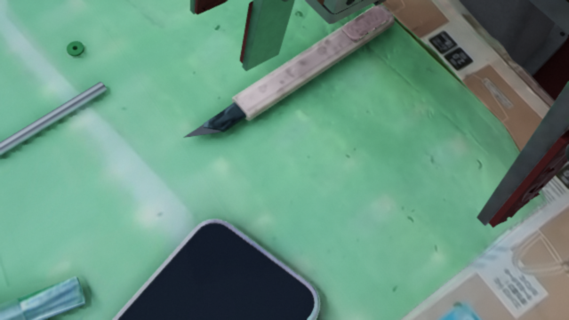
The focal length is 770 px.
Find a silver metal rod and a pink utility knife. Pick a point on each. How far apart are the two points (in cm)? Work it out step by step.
Silver metal rod: pixel (65, 109), depth ~ 43.5 cm
Pink utility knife: pixel (302, 70), depth ~ 44.5 cm
Difference across the image ~ 13.6 cm
Depth difference = 44.5 - 43.5 = 1.0 cm
Total distance = sqrt(difference across the image**2 + depth difference**2) = sqrt(13.6**2 + 1.0**2) = 13.6 cm
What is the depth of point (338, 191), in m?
0.423
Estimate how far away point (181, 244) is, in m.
0.395
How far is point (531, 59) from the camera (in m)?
0.945
